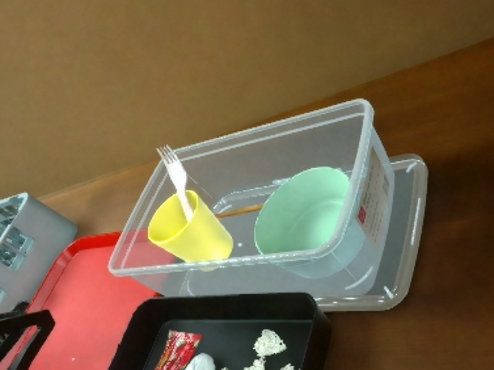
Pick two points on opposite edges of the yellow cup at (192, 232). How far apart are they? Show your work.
True size ≈ 6.7 cm
Opposite edges: (169, 251), (213, 215)
Size in pixels = √((213 − 169)² + (251 − 215)²) = 57 px
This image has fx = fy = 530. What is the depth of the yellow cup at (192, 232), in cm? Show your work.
Distance from the camera = focal length × true size / size in pixels = 530 × 6.7 / 57 = 62.3 cm
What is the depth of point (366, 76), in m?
0.736
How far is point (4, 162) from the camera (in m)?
1.066
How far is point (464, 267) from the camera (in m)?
0.489
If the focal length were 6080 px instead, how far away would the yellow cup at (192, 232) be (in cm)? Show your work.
Distance from the camera = focal length × true size / size in pixels = 6080 × 6.7 / 57 = 714.7 cm
